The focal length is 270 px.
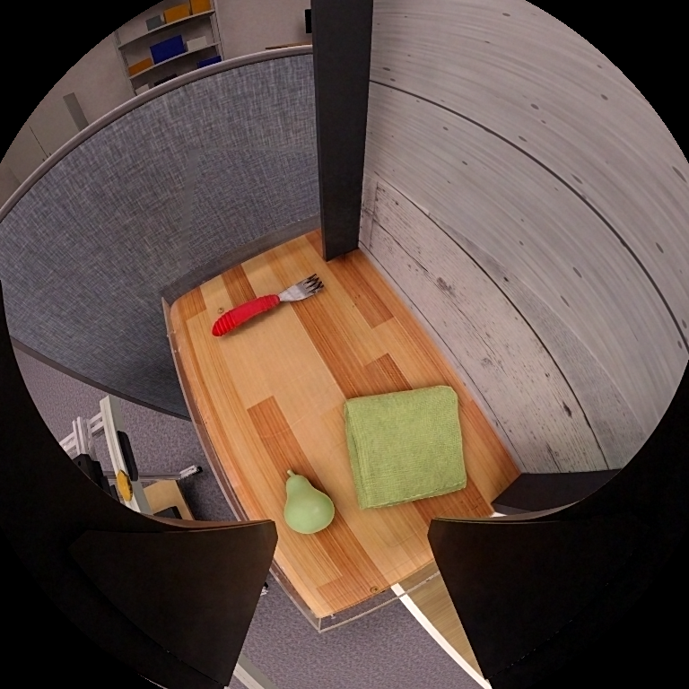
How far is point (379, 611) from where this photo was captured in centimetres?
55.4

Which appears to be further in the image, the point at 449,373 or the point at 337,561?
the point at 449,373

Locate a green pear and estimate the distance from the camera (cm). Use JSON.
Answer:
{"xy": [309, 508], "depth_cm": 17.5}

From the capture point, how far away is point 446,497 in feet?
0.691

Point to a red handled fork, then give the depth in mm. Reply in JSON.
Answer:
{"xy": [298, 294], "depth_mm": 294}

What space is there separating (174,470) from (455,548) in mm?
991

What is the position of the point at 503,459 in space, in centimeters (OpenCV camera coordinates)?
(16.2, 11.7, 22.2)

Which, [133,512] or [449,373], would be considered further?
[449,373]

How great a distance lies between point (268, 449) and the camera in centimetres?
22.9

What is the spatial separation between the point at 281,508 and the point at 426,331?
0.753 feet

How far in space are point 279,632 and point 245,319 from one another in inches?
40.48

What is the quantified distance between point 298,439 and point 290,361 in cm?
7.7

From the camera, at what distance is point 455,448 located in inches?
8.69

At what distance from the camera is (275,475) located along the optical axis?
22.0 cm

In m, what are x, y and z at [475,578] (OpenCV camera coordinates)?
(0.037, 0.065, 0.048)

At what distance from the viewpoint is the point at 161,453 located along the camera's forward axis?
753 mm

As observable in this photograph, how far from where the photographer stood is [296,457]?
0.745 ft

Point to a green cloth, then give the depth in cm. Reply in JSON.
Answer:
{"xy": [404, 466], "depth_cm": 21.6}

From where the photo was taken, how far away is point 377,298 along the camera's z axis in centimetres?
29.5

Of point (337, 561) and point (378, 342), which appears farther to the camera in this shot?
point (378, 342)
